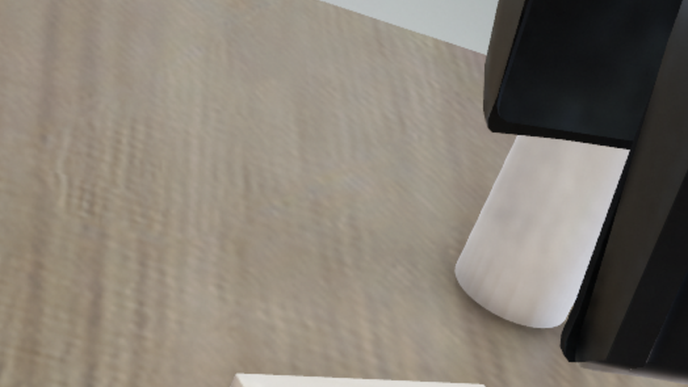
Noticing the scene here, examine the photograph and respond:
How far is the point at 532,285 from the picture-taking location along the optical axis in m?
0.489

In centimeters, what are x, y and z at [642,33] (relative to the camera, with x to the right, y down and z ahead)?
(3.9, -2.1, 27.2)

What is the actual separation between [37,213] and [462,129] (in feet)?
0.530

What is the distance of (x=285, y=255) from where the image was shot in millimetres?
481

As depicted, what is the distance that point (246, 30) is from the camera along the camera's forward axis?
58.2 centimetres

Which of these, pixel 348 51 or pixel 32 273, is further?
pixel 348 51

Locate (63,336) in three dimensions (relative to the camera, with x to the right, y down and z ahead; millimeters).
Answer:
(-56, 29, 419)

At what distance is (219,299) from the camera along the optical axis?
0.454 m

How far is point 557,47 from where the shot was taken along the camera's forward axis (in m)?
0.271

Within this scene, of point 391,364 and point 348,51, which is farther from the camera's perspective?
point 348,51

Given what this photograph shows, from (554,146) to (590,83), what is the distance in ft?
0.660

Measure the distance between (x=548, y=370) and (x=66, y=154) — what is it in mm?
123

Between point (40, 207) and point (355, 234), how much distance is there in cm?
8.3

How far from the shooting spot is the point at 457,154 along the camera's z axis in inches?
22.24

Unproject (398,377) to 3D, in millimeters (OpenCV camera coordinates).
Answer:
(12, 40, 454)

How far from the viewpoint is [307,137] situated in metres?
0.539

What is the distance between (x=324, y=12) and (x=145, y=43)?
82mm

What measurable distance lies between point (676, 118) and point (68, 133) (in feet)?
0.986

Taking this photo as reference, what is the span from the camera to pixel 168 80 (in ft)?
1.760

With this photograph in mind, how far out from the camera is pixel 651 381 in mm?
496
